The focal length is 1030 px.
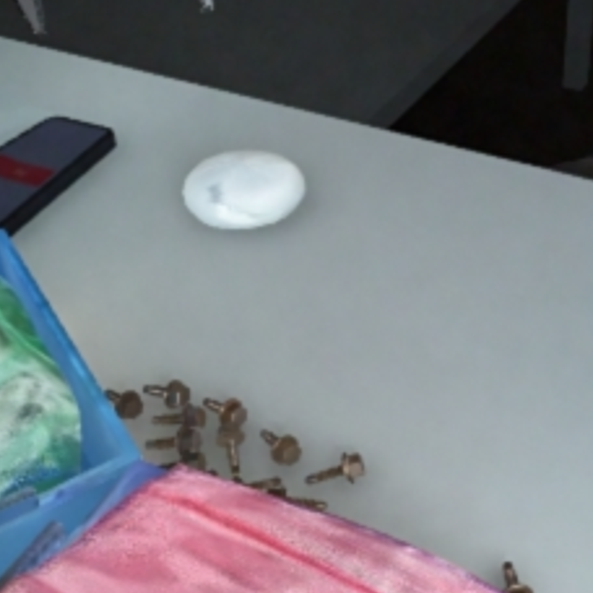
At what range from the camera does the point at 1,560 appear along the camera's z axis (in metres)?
0.31

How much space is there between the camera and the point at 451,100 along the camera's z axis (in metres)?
2.06

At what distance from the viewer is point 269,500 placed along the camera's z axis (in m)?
0.29

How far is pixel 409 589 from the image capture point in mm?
263

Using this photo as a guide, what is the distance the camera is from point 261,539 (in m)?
0.28

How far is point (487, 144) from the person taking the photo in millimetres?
1920

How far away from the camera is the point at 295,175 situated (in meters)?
0.49
